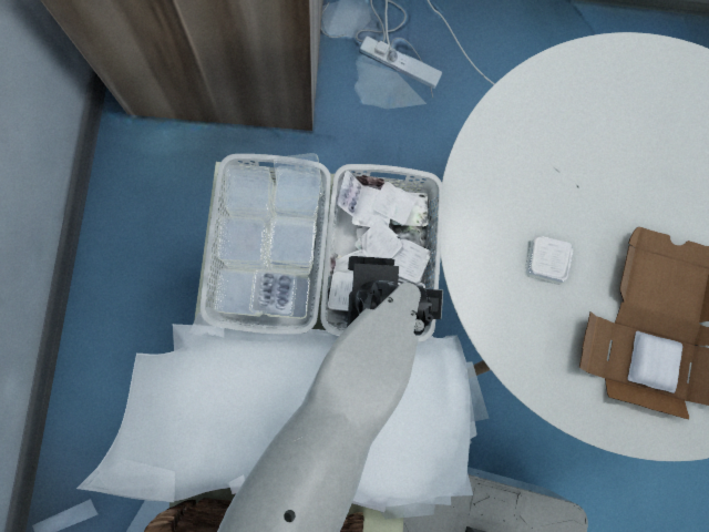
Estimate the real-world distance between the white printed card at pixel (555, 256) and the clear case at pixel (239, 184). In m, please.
Just about 0.56 m.
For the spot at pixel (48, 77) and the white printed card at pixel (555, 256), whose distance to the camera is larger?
That would be the spot at pixel (48, 77).
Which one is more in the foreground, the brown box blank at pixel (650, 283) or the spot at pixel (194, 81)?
That would be the brown box blank at pixel (650, 283).
